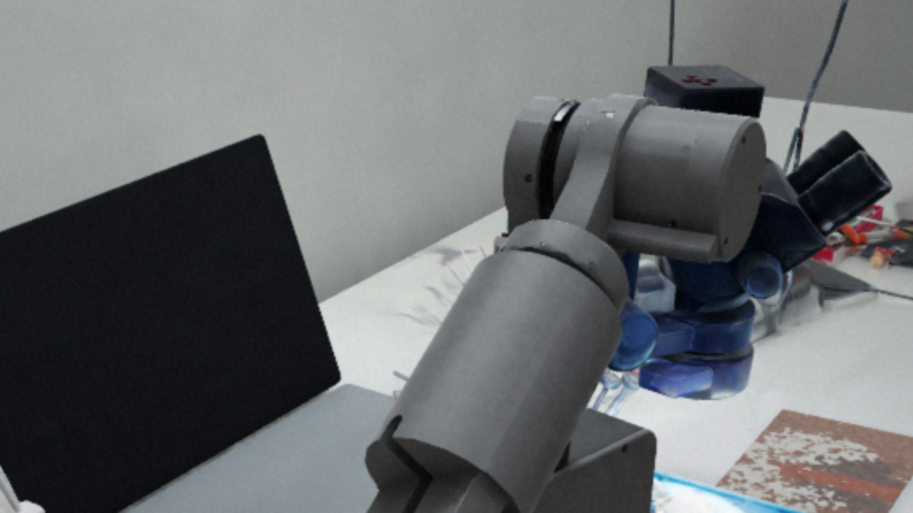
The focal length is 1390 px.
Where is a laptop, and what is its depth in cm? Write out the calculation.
Position in the image: (108, 292)
Edges: (91, 196), (193, 467)
Span in pixels = √((193 − 91)² + (467 − 196)²) = 290 px
True span ≈ 28.7 cm
Depth = focal length × true span / span in pixels = 1390 × 28.7 / 290 = 137.6 cm
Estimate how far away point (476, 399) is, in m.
0.557
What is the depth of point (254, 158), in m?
1.485
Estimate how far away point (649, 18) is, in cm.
237.5
